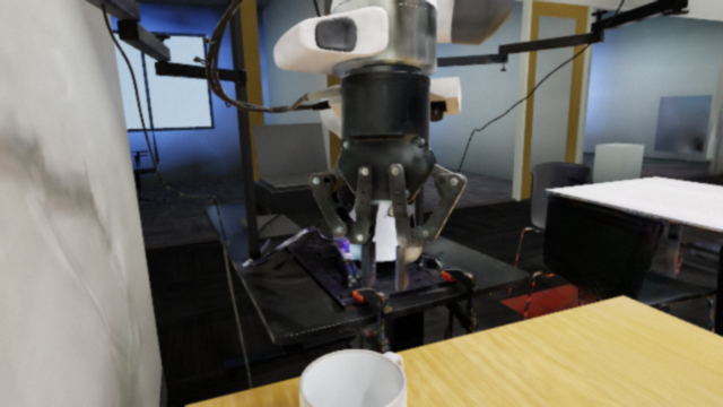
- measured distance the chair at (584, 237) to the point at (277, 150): 124.8 centimetres.
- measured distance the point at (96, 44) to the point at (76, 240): 67.4 centimetres.
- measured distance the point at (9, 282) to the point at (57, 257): 17.2 centimetres.
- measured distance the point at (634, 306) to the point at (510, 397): 37.7 centimetres.
